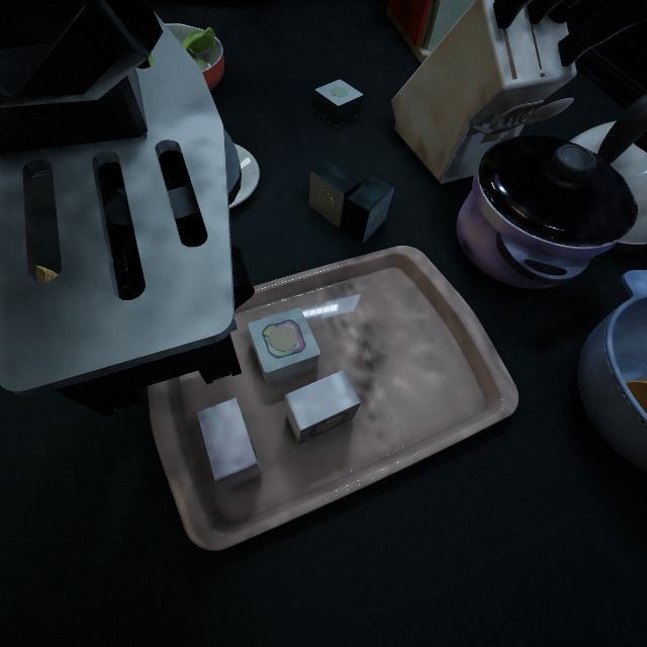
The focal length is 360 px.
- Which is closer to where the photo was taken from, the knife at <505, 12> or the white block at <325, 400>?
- The white block
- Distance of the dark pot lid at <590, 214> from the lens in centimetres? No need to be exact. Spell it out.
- Twenty-four centimetres
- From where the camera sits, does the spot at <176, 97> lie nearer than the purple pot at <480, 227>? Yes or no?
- Yes
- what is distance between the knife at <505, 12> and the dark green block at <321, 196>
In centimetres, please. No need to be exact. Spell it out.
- Seventeen centimetres
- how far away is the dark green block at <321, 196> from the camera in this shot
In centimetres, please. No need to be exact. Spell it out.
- Thirty centimetres
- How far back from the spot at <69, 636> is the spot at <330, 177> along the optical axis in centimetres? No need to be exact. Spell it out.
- Twelve centimetres
